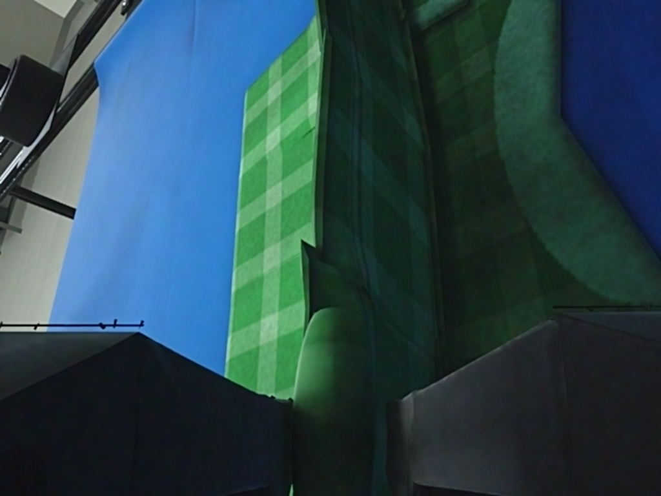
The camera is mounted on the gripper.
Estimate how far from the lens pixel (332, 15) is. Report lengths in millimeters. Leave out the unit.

196

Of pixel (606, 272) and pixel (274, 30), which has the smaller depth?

pixel (606, 272)

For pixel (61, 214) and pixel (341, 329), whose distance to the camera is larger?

pixel (61, 214)

